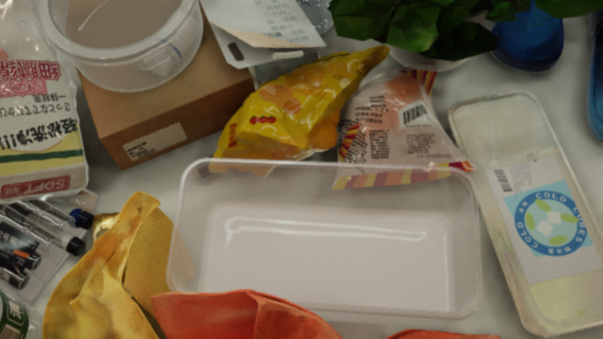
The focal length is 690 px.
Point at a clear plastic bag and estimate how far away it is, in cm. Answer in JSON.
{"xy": [34, 156], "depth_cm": 69.2}
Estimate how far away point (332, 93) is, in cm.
70.3
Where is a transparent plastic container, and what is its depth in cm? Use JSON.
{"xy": [117, 73], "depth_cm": 68.8}
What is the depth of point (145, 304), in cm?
64.1
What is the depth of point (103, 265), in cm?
63.9
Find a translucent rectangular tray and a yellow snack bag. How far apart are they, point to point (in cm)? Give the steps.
Translucent rectangular tray: pixel (369, 273), depth ≈ 69.3 cm
Yellow snack bag: pixel (292, 127), depth ≈ 67.9 cm
Difference across the image ≈ 16.6 cm
Depth difference = 69.3 - 67.9 = 1.4 cm
Distance = sqrt(difference across the image^2 + depth difference^2) = sqrt(16.6^2 + 1.4^2) = 16.7 cm
